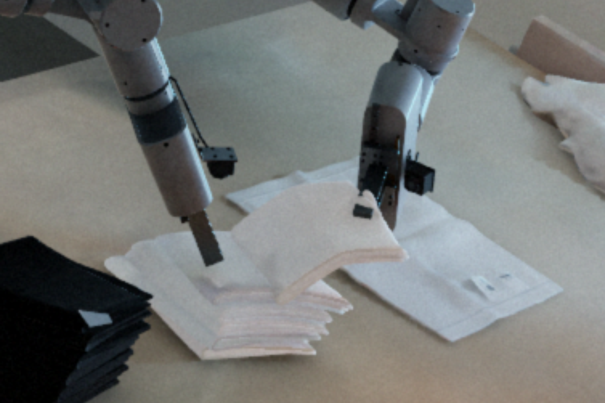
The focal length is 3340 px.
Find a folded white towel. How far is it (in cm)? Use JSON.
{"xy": [280, 240], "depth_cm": 336.3}
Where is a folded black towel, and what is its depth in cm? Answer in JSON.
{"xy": [42, 349], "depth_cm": 301.0}
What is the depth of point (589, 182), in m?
4.160
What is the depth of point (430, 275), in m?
3.692
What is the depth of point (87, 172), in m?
3.553
